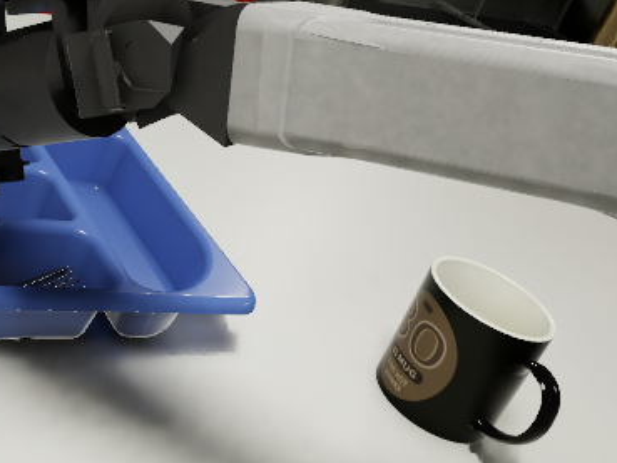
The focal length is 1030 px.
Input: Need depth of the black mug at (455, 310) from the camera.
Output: ~0.665 metres
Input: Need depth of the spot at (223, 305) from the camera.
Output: ~0.626 metres
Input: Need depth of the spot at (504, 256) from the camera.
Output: ~1.039 metres
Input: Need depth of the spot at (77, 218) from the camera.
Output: ~0.632 metres
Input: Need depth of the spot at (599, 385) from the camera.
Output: ~0.877 metres
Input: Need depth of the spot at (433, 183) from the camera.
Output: ~1.141 metres
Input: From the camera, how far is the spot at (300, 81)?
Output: ~0.391 metres
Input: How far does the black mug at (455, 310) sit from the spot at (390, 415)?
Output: ~0.085 metres
